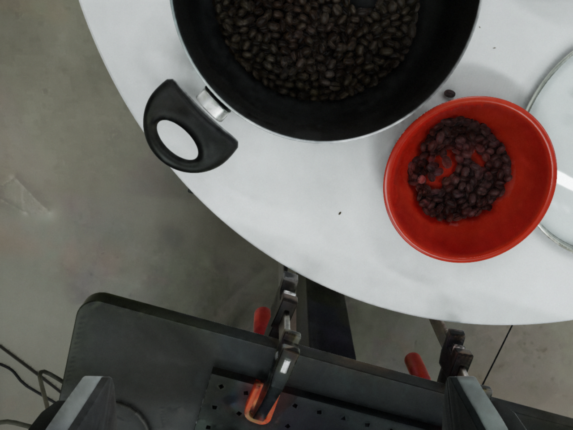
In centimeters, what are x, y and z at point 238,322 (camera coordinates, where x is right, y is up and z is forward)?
(-12.2, -27.5, 149.2)

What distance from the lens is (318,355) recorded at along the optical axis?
585 millimetres

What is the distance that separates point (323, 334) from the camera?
0.766 m

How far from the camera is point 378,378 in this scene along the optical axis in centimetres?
58.4

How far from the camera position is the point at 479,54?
1.863 ft

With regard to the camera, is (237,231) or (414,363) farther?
(414,363)

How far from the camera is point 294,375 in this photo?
583mm

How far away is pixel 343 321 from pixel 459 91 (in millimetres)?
372

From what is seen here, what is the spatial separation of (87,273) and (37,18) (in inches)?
23.74

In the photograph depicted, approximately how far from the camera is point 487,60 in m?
0.570

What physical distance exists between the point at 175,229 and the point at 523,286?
932 millimetres

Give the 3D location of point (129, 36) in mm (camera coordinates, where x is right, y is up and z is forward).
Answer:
(-152, 172, 566)

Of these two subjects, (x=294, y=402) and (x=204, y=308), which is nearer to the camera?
(x=294, y=402)

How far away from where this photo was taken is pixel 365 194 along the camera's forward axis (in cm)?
61.5

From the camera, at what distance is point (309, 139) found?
493 mm

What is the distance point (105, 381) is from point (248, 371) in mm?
453

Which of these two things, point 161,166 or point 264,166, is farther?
point 161,166

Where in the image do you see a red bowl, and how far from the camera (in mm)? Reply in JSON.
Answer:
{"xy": [519, 137], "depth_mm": 566}
